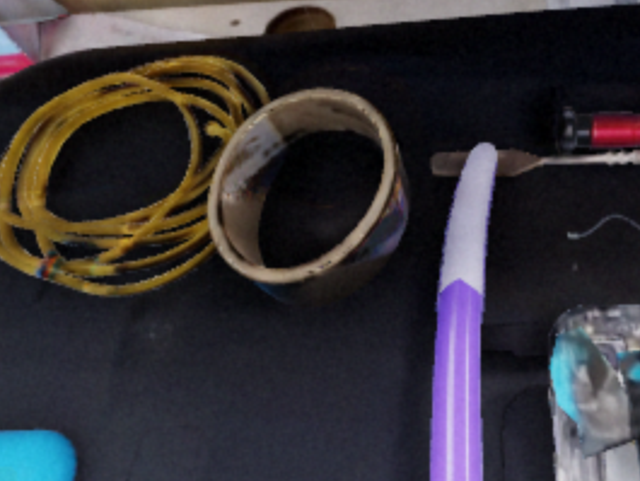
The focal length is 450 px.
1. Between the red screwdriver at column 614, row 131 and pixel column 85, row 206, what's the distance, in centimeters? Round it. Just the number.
14
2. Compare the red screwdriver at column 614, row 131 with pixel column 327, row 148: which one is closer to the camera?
red screwdriver at column 614, row 131
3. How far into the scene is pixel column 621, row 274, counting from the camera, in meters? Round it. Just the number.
0.09
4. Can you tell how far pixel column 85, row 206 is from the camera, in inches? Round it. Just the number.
6
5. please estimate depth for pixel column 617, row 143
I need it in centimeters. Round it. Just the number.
10
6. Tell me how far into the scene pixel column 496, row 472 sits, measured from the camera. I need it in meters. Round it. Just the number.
0.09
